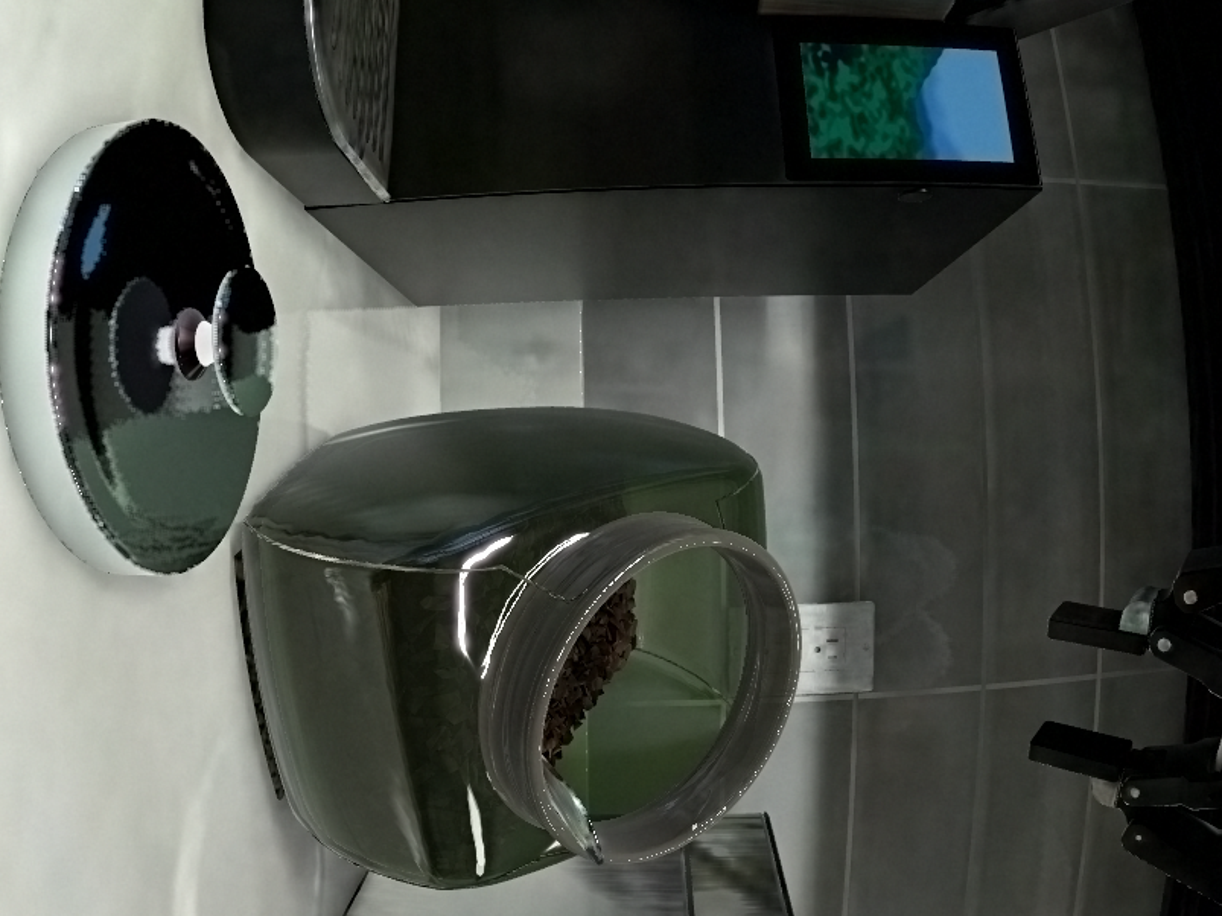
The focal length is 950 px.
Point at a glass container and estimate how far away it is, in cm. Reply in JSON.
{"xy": [369, 578], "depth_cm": 28.0}
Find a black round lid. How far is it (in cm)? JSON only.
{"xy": [110, 381], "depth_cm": 20.9}
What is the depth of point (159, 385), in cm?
23.1
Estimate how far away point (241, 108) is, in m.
0.308
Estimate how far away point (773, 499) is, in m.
0.682
